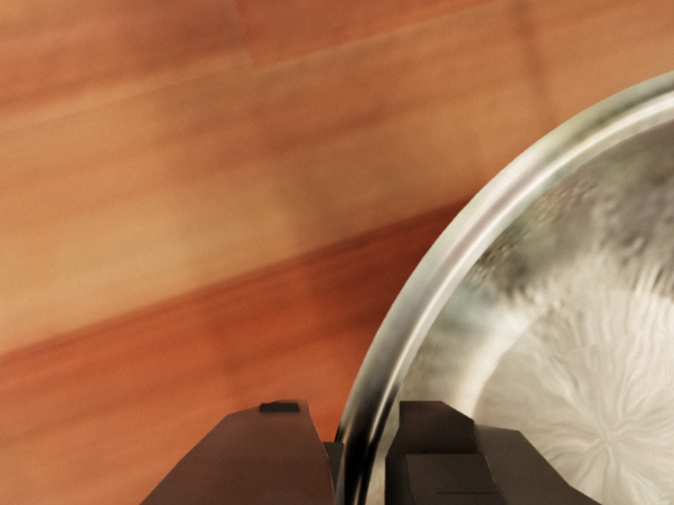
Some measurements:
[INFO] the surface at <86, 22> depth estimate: 129 mm
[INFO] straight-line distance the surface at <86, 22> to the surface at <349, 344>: 61 mm
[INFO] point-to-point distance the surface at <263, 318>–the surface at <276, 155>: 24 mm
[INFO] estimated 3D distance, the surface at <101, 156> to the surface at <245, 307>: 30 mm
